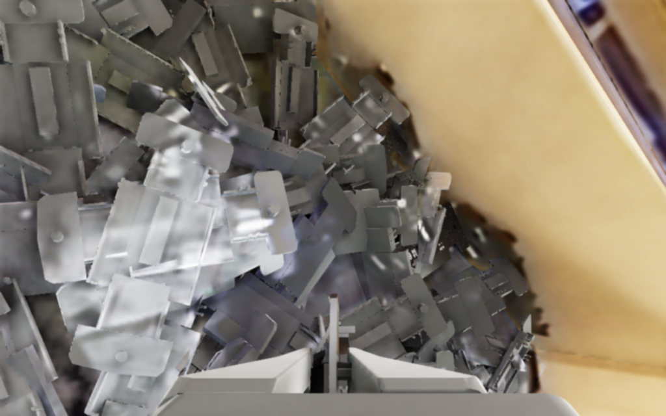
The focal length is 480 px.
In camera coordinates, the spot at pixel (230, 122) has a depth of 0.302m.
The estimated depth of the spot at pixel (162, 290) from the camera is 0.245m.
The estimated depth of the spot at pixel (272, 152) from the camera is 0.319m.
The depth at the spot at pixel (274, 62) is 0.365m.
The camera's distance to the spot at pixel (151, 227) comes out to 0.244m.
